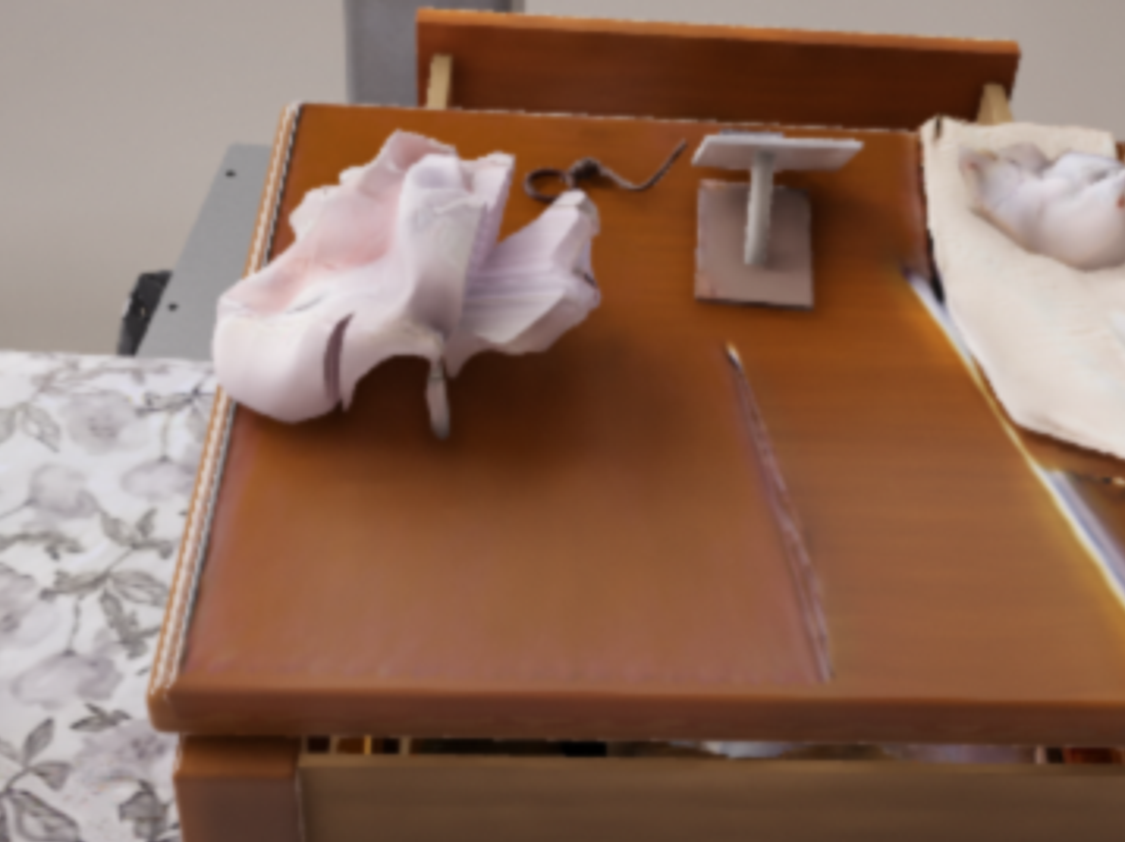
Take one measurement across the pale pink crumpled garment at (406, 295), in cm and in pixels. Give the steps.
Real size ≈ 9.9 cm
Opposite edges: (315, 188), (464, 362)
Size in the image = √((464 − 315)² + (362 − 188)²) = 229 px
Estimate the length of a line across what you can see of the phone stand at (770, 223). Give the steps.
Real size ≈ 8.3 cm
Opposite edges: (763, 307), (778, 132)
Size in the image = √((778 − 763)² + (307 − 132)²) = 176 px
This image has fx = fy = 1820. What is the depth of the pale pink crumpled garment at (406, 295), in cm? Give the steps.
Depth = focal length × real size / size in the image = 1820 × 9.9 / 229 = 78.7 cm
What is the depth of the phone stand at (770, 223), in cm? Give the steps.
Depth = focal length × real size / size in the image = 1820 × 8.3 / 176 = 85.8 cm
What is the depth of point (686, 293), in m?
0.867
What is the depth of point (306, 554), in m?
0.721
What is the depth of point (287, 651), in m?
0.683
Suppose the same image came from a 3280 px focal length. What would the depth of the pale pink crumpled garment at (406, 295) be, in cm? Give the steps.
Depth = focal length × real size / size in the image = 3280 × 9.9 / 229 = 141.8 cm
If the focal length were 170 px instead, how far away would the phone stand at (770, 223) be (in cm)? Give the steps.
Depth = focal length × real size / size in the image = 170 × 8.3 / 176 = 8.0 cm
